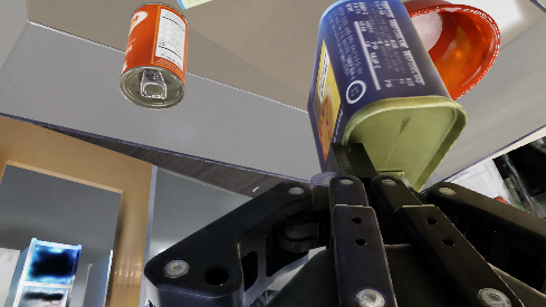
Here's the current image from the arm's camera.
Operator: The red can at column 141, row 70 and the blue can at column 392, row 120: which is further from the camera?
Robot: the red can
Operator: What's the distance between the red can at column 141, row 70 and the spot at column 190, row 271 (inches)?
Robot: 10.0 in
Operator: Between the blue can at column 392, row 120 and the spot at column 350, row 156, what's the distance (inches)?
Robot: 1.0 in
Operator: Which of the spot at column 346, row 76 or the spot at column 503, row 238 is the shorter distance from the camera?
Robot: the spot at column 503, row 238
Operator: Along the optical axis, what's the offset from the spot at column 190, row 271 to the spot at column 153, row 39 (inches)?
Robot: 9.1 in
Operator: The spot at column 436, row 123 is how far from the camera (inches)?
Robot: 6.3 in
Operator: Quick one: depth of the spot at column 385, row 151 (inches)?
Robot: 6.9 in
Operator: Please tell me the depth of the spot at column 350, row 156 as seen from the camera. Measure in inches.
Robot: 5.9 in
